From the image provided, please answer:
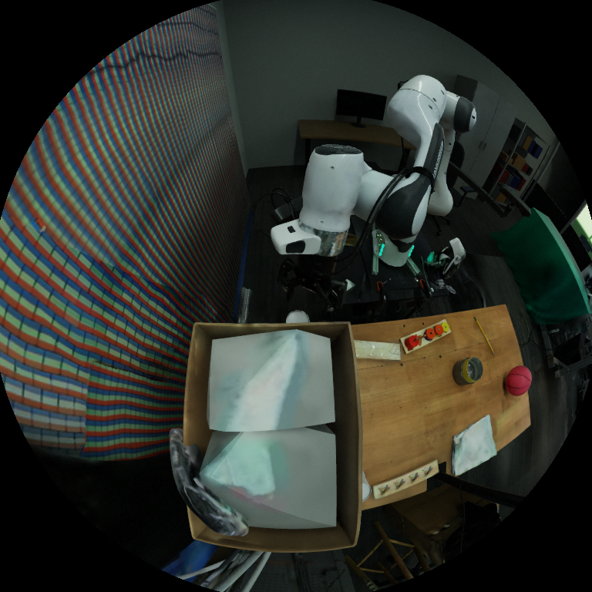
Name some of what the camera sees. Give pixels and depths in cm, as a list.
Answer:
- pale plank [388, 352]: 56.1 cm
- white folded cloth [465, 443]: 39.7 cm
- pink basketball [519, 378]: 40.0 cm
- wooden board [423, 474]: 37.6 cm

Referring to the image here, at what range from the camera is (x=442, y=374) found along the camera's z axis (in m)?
0.541

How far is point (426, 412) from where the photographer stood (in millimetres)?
490

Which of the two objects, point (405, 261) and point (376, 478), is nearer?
point (376, 478)

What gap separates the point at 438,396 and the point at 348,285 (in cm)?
53.6

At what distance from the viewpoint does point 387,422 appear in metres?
0.489

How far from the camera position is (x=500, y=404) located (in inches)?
17.66

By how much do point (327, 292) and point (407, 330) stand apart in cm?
37.5

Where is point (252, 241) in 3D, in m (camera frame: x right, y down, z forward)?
(-0.419, -0.523, 1.952)

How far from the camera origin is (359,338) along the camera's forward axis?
61.7cm

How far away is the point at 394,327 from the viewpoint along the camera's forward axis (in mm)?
627

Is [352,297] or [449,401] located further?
[352,297]

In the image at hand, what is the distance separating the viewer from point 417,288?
2.753 feet

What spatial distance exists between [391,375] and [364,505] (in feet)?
1.376

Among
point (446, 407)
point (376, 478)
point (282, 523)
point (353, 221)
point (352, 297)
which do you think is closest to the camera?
point (282, 523)

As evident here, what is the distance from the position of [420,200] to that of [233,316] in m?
1.440

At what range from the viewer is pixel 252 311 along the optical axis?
1.603 m

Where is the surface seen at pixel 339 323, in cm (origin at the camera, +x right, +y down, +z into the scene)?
(6.7, 4.2, 31.9)
